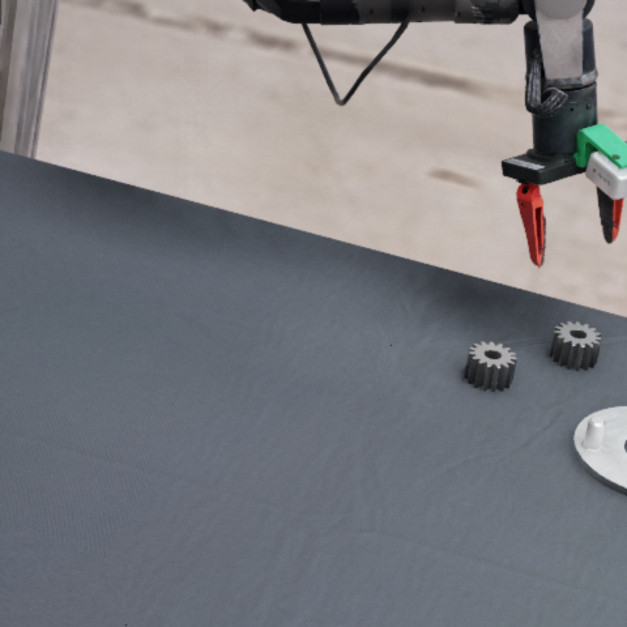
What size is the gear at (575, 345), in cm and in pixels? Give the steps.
Physical span: about 4.2 cm
Edges: (552, 341), (599, 351)
Apparent span = sqrt((599 - 552)^2 + (351 - 341)^2) = 48 px
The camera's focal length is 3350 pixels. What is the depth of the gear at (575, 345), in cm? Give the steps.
Depth = focal length * physical span / apparent span = 3350 * 4.2 / 48 = 293.1 cm
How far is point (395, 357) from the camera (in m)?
2.914
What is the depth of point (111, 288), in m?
2.936
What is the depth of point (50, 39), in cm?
365.2
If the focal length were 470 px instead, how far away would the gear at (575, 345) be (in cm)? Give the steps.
Depth = focal length * physical span / apparent span = 470 * 4.2 / 48 = 41.1 cm
